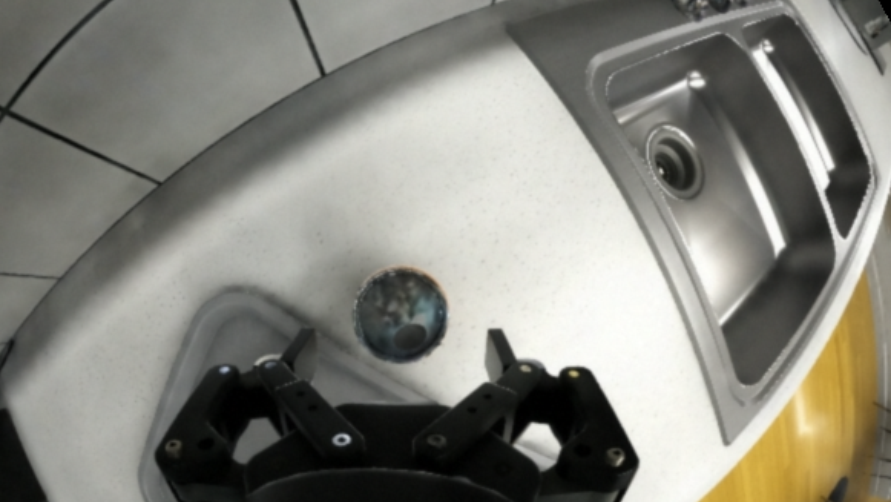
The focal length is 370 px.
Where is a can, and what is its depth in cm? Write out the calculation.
Position in the image: (419, 310)
Opposite edges: (401, 265), (401, 363)
Apparent span = 363 - 265 = 98 px
Real span ≈ 5.5 cm
Depth = focal length · real span / apparent span = 370 · 5.5 / 98 = 20.8 cm
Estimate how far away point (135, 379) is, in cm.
30.1
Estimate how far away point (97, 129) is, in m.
0.194
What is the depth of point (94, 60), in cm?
14.4
